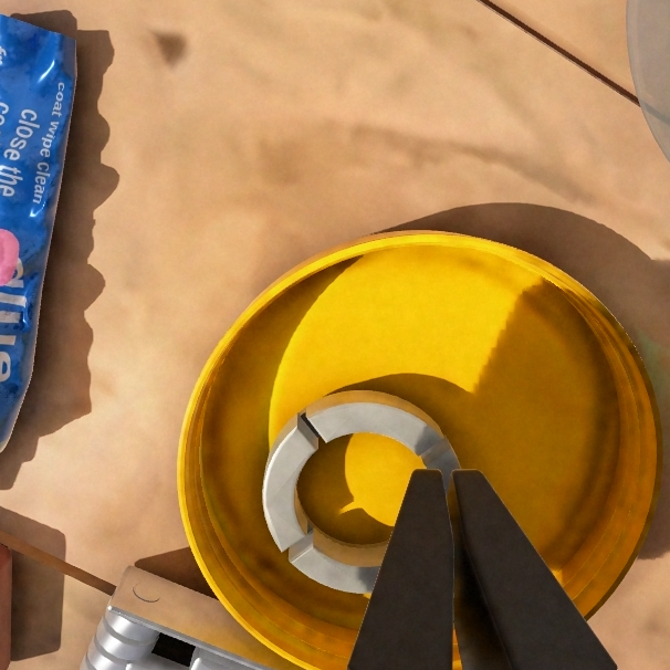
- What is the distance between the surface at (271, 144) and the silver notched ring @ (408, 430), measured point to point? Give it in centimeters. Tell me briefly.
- 6 cm
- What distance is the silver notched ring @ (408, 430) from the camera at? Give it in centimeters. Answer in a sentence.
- It's 14 cm away.
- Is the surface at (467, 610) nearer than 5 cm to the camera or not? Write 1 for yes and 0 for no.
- 0
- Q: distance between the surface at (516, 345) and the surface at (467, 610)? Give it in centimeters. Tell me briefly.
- About 7 cm.
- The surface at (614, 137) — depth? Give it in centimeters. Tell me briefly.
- Estimated at 15 cm.
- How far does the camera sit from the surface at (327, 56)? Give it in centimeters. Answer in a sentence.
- I'd say 14 cm.
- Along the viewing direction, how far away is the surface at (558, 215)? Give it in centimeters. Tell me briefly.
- Estimated at 15 cm.
